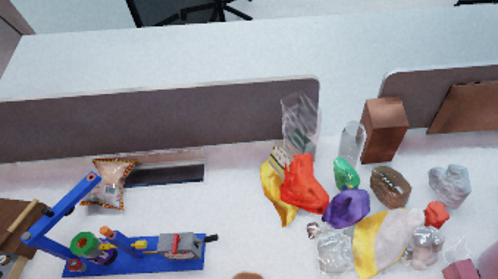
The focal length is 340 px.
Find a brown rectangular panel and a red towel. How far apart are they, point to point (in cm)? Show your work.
Brown rectangular panel: pixel (488, 106), depth ≈ 117.7 cm
Red towel: pixel (300, 190), depth ≈ 107.1 cm
Offset across the image ≈ 71.3 cm
Depth offset = 117.7 − 107.1 = 10.6 cm
Straight-line distance = √(offset across the image² + depth offset²) = √(71.3² + 10.6²) = 72.1 cm
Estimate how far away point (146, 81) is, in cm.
144.5
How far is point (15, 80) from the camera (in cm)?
145.0
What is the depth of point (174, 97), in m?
1.005
